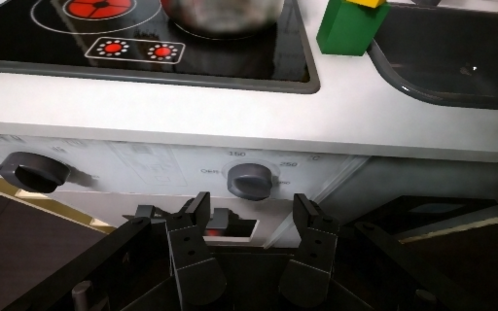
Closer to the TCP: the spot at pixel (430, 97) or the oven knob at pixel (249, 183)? oven knob at pixel (249, 183)
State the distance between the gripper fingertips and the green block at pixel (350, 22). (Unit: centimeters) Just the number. 15.9
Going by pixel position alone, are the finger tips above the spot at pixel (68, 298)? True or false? true
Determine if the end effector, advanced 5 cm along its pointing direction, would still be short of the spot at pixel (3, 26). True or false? false
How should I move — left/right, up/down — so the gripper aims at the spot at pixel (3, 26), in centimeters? 19.3 to the left; 13.5 up
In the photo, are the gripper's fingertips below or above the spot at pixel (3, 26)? below
